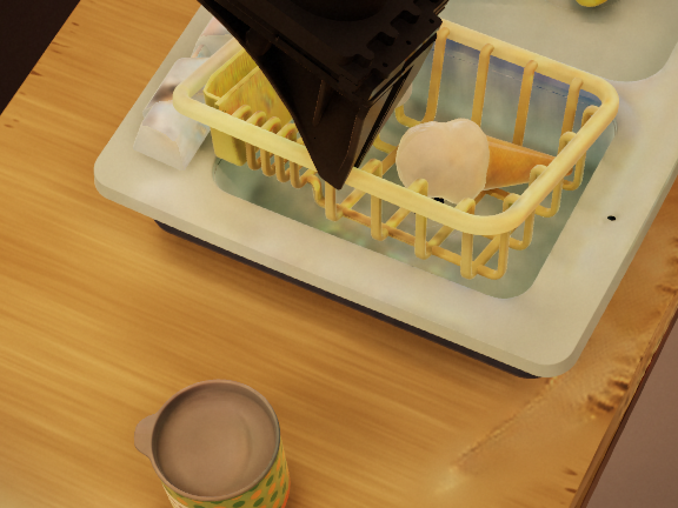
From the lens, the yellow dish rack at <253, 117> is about 38.9 inches away.
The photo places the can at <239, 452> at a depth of 39.1 inches.
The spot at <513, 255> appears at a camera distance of 41.5 inches.
